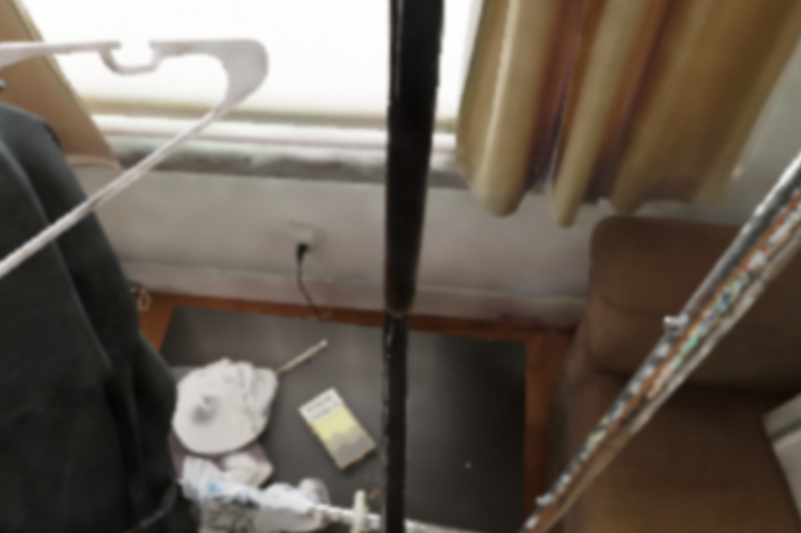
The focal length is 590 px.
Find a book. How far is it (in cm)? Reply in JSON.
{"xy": [332, 433], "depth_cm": 132.9}
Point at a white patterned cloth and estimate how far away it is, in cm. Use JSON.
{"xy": [224, 529], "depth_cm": 96.0}
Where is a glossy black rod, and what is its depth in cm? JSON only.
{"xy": [409, 41], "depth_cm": 7.2}
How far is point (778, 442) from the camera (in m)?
1.290
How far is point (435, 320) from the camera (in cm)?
204.8
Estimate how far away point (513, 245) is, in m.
1.735
